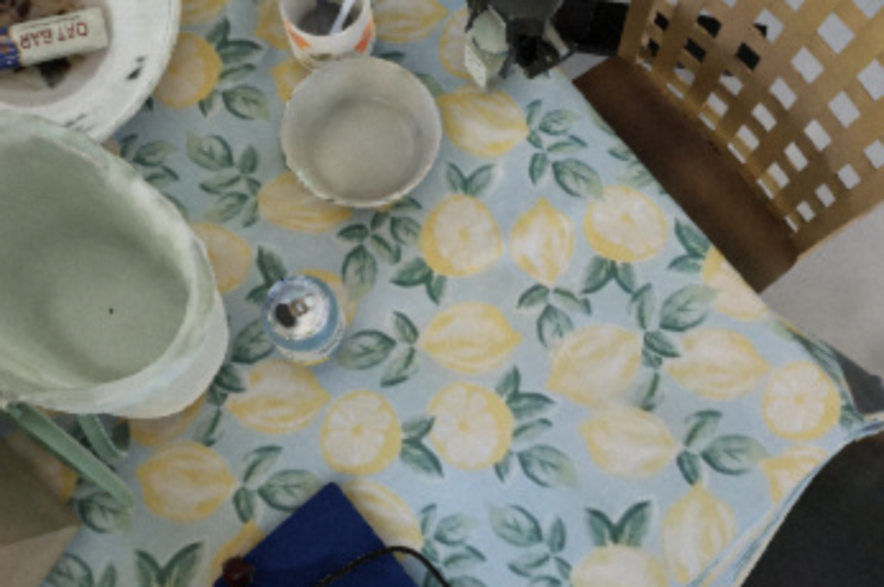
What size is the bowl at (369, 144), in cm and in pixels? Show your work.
Physical size: about 14.8 cm
Edges: (281, 131), (442, 131)
Size in pixels = 442 - 281 = 161 px
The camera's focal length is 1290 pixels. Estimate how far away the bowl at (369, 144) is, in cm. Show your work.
Depth = focal length * physical size / size in pixels = 1290 * 14.8 / 161 = 118.6 cm
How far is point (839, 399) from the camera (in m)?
1.163
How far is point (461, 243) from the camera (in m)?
1.211
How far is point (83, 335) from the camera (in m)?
1.170
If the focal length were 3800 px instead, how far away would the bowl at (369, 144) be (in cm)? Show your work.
Depth = focal length * physical size / size in pixels = 3800 * 14.8 / 161 = 349.3 cm
